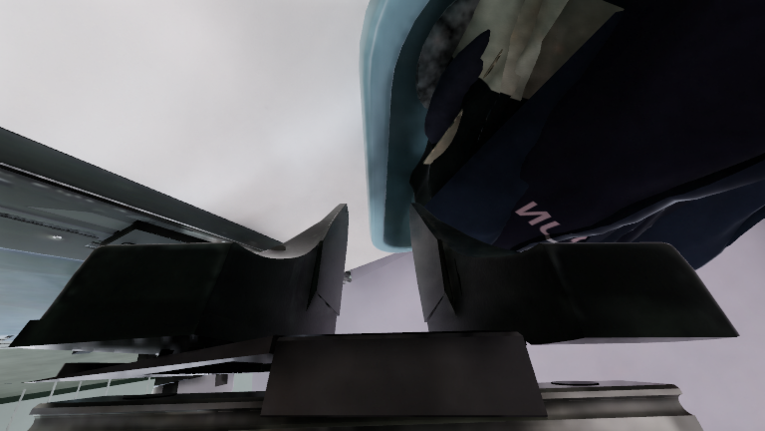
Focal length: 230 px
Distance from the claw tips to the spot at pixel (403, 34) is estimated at 0.084 m.
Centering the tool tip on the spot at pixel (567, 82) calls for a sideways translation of 0.086 m to the right.
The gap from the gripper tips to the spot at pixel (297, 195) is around 0.156 m.
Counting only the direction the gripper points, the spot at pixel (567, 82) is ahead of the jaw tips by 0.022 m.
